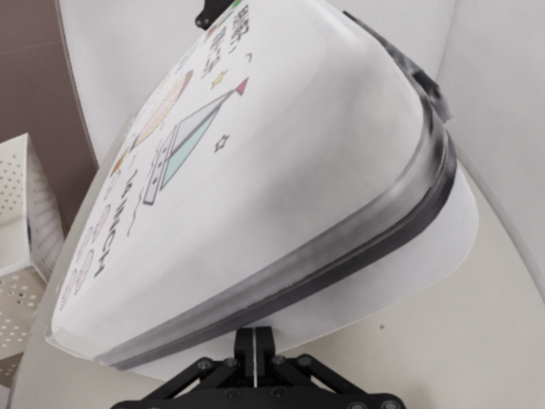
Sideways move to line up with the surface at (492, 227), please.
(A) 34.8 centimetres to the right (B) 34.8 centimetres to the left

A

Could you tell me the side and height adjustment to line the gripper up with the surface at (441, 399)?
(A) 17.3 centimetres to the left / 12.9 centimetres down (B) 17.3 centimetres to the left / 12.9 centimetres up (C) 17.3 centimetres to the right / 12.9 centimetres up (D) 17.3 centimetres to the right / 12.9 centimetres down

D

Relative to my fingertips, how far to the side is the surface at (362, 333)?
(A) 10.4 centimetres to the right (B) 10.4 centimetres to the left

A

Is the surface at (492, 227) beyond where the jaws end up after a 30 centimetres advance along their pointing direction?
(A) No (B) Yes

A

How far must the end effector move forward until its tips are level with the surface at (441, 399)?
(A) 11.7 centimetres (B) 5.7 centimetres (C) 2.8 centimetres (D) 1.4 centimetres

B

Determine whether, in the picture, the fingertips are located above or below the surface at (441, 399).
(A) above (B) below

A

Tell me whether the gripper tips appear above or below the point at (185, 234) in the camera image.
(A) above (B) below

B

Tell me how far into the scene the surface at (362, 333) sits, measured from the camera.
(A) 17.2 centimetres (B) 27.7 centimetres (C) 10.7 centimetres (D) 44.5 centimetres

B

